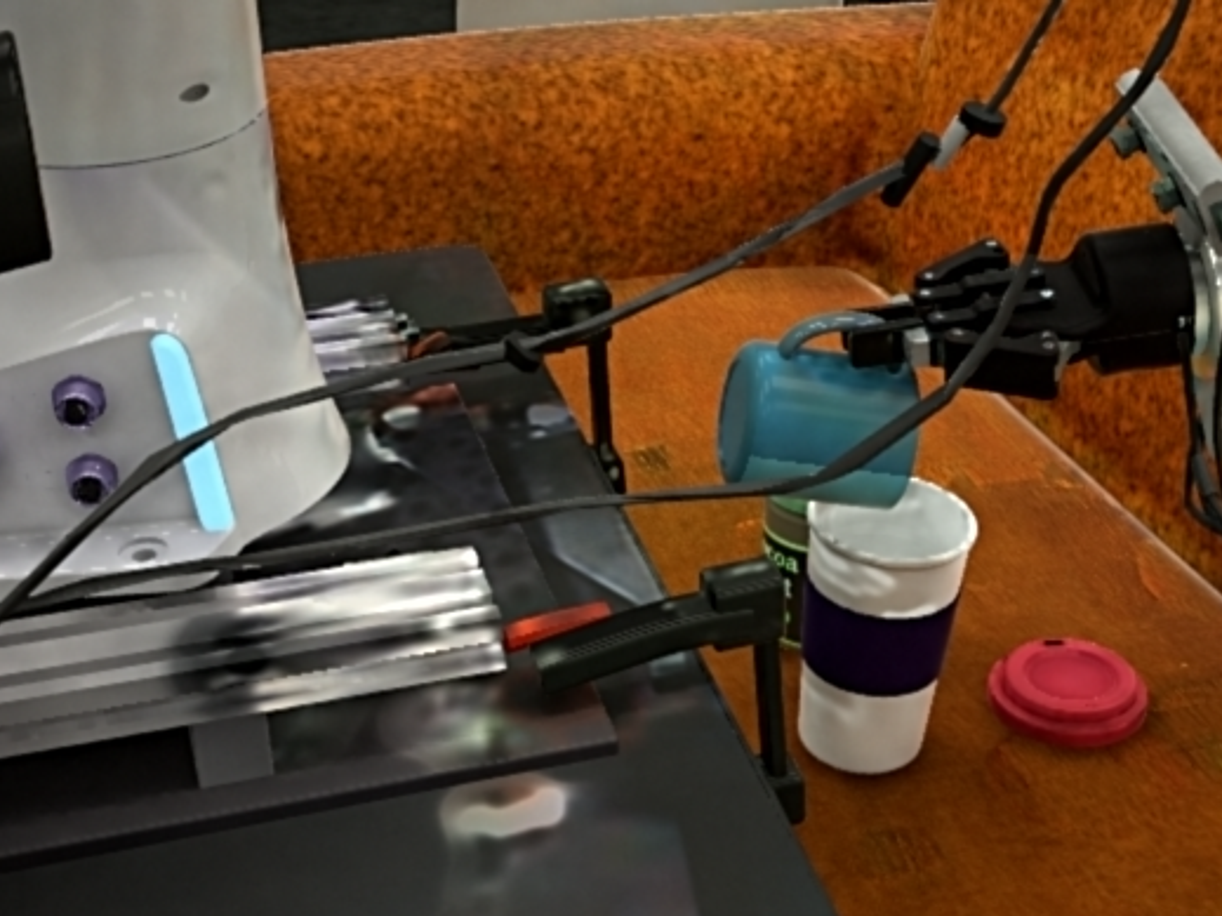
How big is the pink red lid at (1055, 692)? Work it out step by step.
Actual size: about 9.5 cm
Opposite edges: (987, 692), (1146, 692)
Size in the image = 1146 - 987 = 159 px
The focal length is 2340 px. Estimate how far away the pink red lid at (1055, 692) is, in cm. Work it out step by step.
Distance from the camera = focal length * actual size / size in the image = 2340 * 9.5 / 159 = 139.8 cm
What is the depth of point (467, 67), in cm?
182.7
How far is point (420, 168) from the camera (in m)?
1.781
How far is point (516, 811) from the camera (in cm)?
80.1
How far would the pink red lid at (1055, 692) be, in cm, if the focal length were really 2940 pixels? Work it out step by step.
Distance from the camera = focal length * actual size / size in the image = 2940 * 9.5 / 159 = 175.7 cm
